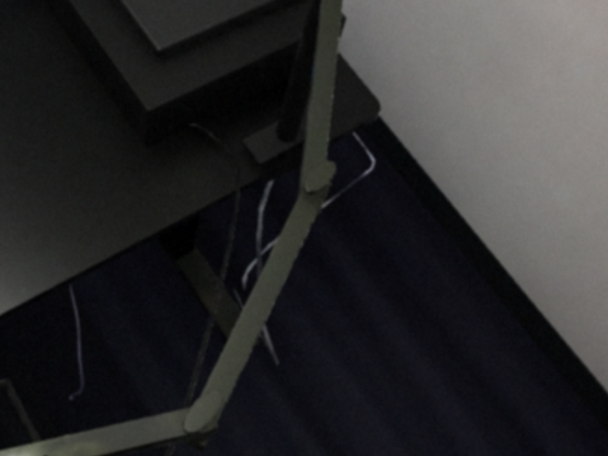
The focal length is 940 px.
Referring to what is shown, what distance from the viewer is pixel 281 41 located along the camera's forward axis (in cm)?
124.0

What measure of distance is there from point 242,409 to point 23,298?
96.7 centimetres

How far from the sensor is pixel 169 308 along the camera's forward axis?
2.081 meters

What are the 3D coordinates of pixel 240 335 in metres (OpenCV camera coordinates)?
(-0.049, 0.083, 0.728)

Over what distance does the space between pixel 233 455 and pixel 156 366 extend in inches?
9.82

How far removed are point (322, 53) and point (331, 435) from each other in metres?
1.278

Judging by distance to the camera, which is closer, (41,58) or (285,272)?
(285,272)

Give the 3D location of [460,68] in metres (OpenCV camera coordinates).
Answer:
(0.321, -0.327, 1.928)

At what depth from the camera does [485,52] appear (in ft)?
6.031

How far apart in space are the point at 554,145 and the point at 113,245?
976 mm

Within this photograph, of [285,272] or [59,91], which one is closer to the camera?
[285,272]

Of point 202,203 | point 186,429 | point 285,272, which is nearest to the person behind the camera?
point 186,429

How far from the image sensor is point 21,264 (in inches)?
44.58

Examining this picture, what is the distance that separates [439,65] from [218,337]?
2.482ft

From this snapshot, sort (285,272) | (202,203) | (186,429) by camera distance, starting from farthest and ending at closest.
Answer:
(202,203)
(285,272)
(186,429)

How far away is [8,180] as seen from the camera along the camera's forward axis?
117.9 cm

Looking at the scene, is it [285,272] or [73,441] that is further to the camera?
[285,272]

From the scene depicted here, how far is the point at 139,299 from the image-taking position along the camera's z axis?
2.079 metres

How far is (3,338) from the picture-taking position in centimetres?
199.0

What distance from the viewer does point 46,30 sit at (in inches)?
50.83

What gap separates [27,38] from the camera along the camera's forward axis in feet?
4.201

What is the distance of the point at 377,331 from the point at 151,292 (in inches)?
20.31

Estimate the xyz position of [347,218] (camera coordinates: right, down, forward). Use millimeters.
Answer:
(104, -24, 2256)
